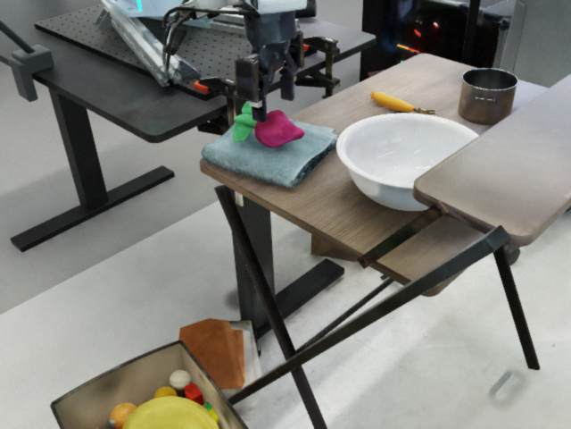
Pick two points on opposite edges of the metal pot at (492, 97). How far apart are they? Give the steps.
Physical span: about 8.8 cm
Opposite edges: (460, 93), (513, 99)
Span in pixels = sqrt((513 - 460)^2 + (99 - 93)^2) = 53 px
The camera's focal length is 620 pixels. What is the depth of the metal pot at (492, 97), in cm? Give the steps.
Distance from the camera = focal length * physical span / span in pixels = 620 * 8.8 / 53 = 102.9 cm
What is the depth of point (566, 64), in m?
1.58
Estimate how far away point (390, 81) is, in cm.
122.1
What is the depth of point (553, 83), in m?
1.62
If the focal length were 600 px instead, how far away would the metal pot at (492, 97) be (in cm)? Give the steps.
Distance from the camera = focal length * physical span / span in pixels = 600 * 8.8 / 53 = 99.6 cm
